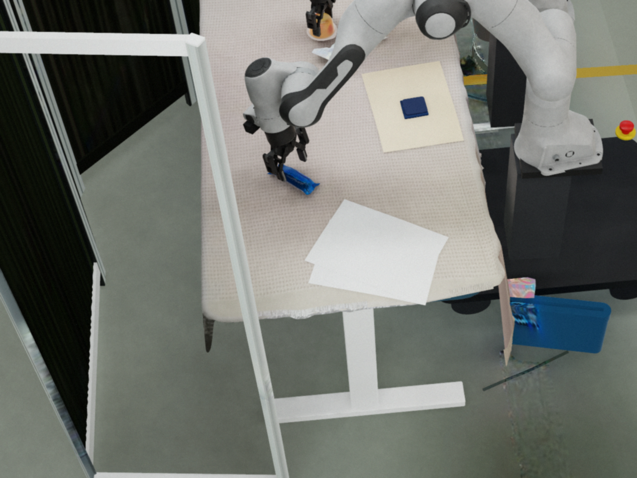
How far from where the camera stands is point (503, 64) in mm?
3540

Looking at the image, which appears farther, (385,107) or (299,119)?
(385,107)

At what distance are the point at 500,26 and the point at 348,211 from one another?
2.041ft

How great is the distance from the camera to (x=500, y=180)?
153.22 inches

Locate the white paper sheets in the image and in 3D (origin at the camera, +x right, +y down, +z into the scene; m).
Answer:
(342, 249), at (0.058, 0.026, 3.042)

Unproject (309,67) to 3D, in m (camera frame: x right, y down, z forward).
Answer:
(-0.021, -0.410, 2.947)

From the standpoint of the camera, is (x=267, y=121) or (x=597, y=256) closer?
(x=267, y=121)

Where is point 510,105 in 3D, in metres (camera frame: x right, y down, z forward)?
(0.574, -0.399, 3.676)

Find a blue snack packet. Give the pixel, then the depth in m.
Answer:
(304, 180), 3.154 m

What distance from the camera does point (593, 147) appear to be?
10.226 feet

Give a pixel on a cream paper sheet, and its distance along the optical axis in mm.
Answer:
[433,81], 3367 mm

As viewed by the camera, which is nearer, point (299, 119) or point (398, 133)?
point (299, 119)

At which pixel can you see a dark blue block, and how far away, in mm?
[407, 104], 3310 mm

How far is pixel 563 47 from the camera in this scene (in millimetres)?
2851

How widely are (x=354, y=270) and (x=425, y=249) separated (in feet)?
0.601

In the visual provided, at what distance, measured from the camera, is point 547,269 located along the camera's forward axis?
3674 millimetres

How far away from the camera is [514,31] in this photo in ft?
9.185

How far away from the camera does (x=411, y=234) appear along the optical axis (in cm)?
305.7

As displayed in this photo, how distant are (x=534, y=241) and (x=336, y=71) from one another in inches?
34.63

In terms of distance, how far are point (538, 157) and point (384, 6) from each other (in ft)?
2.040

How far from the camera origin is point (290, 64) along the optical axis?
9.653 ft
